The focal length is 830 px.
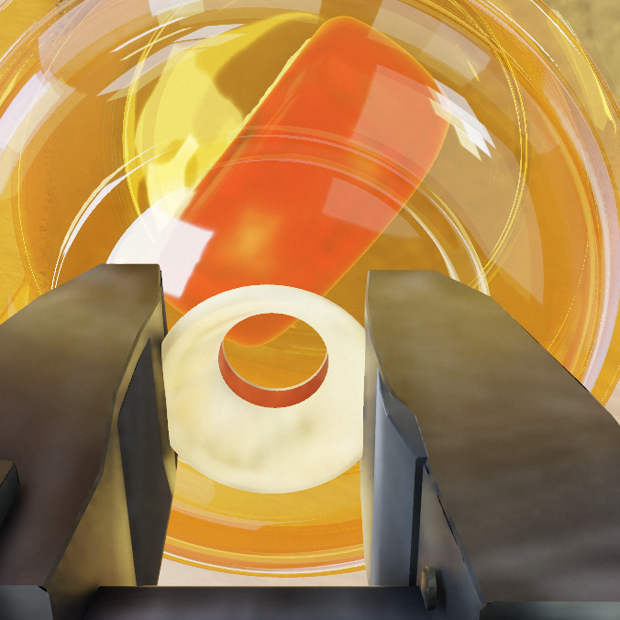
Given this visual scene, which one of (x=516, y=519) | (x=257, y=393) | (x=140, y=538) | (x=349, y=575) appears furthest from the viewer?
(x=349, y=575)

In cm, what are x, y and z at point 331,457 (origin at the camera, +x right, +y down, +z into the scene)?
(0.2, 1.5, 8.5)

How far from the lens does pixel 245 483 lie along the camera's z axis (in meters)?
0.09

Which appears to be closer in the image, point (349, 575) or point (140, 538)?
point (140, 538)

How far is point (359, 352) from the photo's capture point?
0.258 ft

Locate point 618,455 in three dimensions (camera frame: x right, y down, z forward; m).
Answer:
(0.019, 0.009, 0.051)

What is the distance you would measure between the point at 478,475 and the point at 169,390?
40 mm

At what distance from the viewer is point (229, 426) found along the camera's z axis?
88 millimetres

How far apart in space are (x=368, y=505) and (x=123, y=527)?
0.02 metres

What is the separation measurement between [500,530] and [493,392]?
0.02m

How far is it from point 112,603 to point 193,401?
0.03 meters

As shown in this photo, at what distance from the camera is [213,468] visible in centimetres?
8.5

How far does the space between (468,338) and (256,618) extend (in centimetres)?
2.9

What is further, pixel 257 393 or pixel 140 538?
pixel 257 393

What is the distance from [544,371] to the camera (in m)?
0.06

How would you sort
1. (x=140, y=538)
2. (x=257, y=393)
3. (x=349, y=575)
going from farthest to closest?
1. (x=349, y=575)
2. (x=257, y=393)
3. (x=140, y=538)

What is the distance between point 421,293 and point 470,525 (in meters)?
0.04

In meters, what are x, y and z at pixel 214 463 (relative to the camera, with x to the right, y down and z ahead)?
(-0.010, 0.016, 0.085)

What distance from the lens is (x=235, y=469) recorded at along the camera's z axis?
0.281 ft

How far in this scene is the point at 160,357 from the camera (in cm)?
7.9

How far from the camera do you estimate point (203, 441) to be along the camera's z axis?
0.09 meters

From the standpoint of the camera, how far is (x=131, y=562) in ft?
0.21
